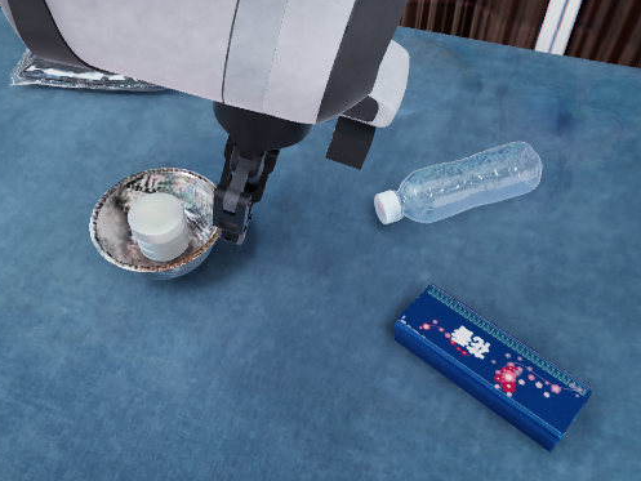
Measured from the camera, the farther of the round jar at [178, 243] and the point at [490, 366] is the round jar at [178, 243].
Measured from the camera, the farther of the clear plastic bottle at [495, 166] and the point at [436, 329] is the clear plastic bottle at [495, 166].
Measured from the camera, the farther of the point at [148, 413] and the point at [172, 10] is the point at [148, 413].
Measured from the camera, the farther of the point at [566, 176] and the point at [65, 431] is the point at [566, 176].
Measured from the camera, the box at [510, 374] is 0.542 m away.
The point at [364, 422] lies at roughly 0.559 m from the camera.
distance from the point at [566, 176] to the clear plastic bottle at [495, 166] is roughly 0.113 m
